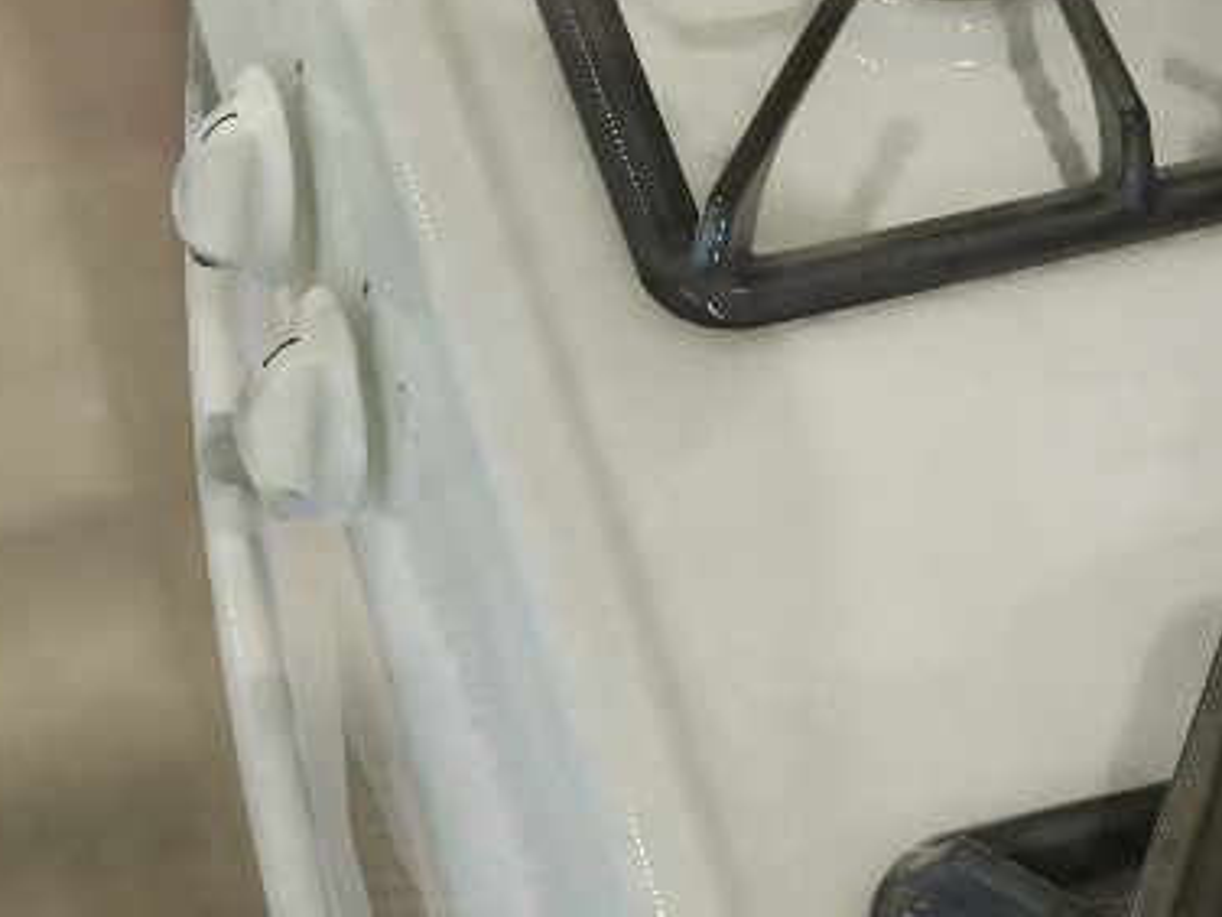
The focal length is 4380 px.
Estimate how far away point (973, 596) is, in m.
0.975
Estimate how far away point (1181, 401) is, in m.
1.007
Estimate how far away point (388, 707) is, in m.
1.209
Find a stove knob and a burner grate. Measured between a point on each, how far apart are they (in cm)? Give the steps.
Stove knob: pixel (326, 427), depth ≈ 108.2 cm
Burner grate: pixel (703, 284), depth ≈ 101.8 cm
Difference in the image plane ≈ 9.7 cm
Depth difference = 108.2 − 101.8 = 6.4 cm
Distance = √(difference in the image plane² + depth difference²) = √(9.7² + 6.4²) = 11.6 cm
